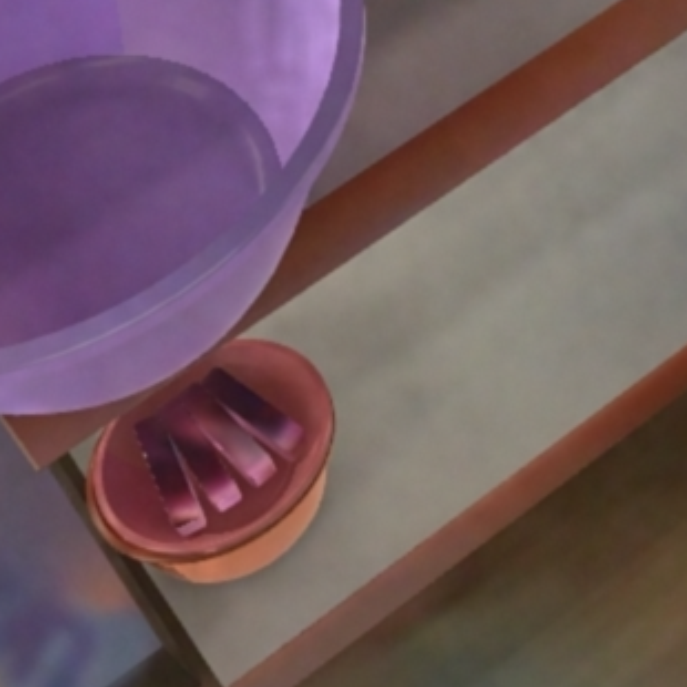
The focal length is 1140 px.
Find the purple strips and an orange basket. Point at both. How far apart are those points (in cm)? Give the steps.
Purple strips: pixel (231, 413), depth ≈ 93.4 cm
Orange basket: pixel (236, 566), depth ≈ 95.5 cm
Gap across the image ≈ 12.9 cm
Depth gap = 95.5 − 93.4 = 2.1 cm
Distance = √(gap across the image² + depth gap²) = √(12.9² + 2.1²) = 13.1 cm
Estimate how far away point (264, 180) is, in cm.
57.3
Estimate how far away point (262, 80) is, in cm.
57.4
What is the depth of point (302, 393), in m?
0.954
